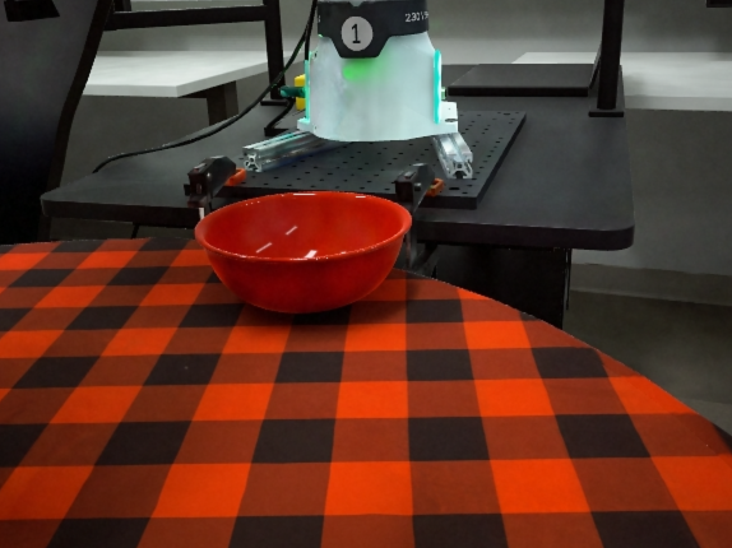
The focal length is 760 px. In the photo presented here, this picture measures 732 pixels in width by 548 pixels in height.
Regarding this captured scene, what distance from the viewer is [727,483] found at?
36.2cm

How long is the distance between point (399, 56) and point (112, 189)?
1.115 feet

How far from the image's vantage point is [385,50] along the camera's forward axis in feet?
2.564

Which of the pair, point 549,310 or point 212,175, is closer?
point 212,175

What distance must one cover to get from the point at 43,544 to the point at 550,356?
304mm

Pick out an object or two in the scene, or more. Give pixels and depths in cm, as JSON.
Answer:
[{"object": "red bowl", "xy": [283, 272], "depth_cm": 51.0}, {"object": "flat black slab", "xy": [499, 86], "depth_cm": 132.3}]

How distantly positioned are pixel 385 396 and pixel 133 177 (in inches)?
21.45

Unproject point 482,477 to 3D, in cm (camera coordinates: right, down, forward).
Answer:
(5.7, 9.9, 37.3)

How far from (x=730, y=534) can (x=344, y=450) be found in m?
0.182

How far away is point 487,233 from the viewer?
2.214 ft

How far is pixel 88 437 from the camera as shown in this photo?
41.6 centimetres

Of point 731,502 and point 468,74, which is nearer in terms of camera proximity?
point 731,502

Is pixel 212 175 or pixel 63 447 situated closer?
pixel 63 447

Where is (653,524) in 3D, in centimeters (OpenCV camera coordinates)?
(12.7, 11.1, 33.8)

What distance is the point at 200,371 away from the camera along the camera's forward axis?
0.480 m

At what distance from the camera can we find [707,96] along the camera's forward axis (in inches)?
55.86

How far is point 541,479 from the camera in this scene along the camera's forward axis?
37.0 centimetres

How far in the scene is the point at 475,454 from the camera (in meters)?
0.390
